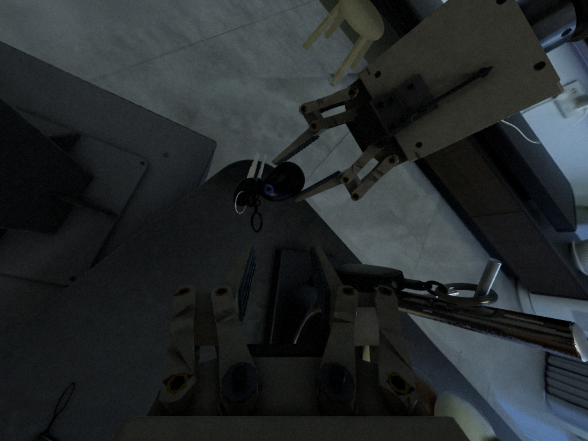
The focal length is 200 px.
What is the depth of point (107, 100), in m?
0.440
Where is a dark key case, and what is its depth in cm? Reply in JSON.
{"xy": [367, 278], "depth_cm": 20.4}
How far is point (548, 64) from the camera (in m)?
0.112
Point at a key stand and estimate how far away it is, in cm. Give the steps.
Position in the image: (510, 324)
Edges: (489, 335), (497, 307)
Span in the image = sqrt((497 - 489)^2 + (335 - 307)^2) = 29 px
True span ≈ 1.9 cm
Distance from the camera = focal length * true span / span in the image = 200 * 1.9 / 29 = 13.1 cm
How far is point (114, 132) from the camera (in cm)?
42.9
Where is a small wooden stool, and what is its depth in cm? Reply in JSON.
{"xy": [367, 15], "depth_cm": 105.7}
